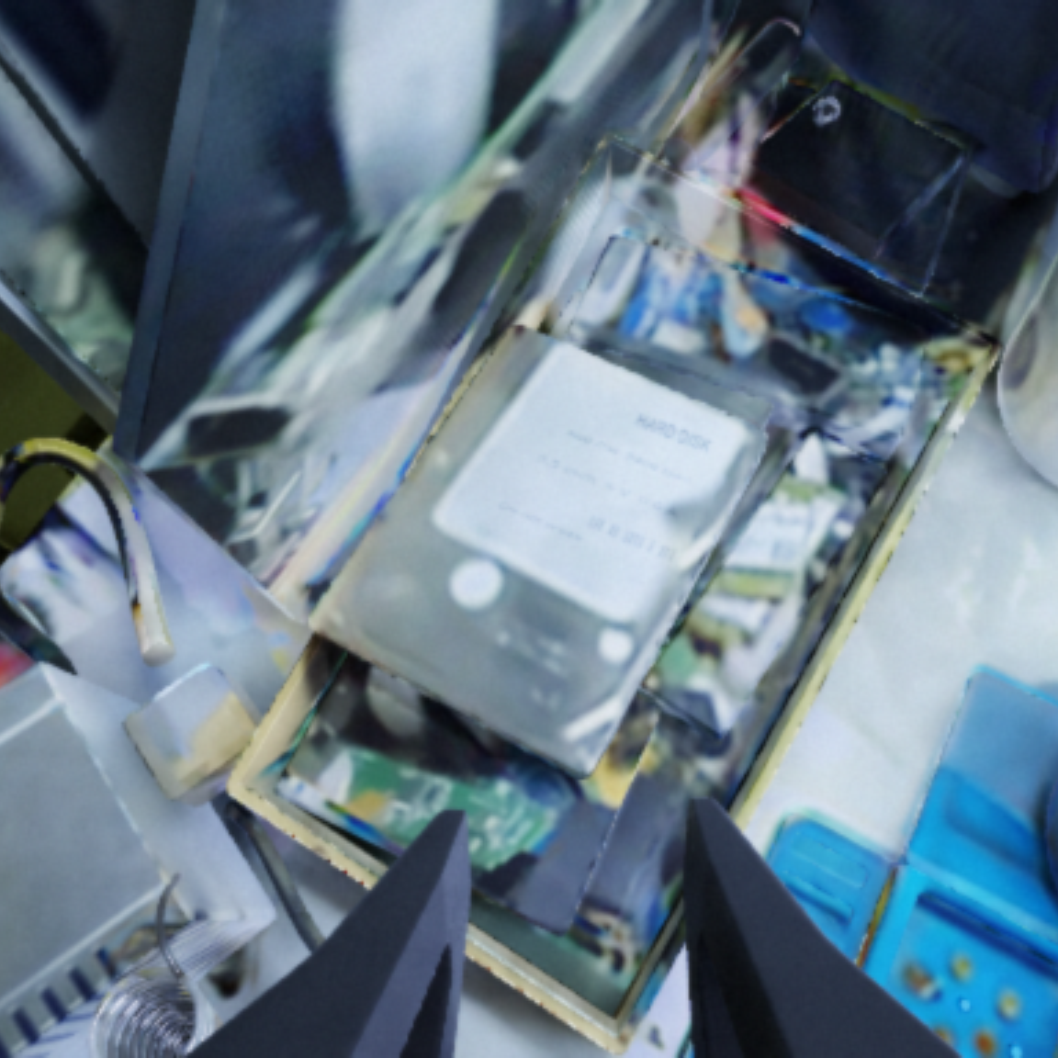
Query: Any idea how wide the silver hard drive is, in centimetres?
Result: 6.9
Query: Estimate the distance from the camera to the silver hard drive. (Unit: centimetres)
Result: 18.9
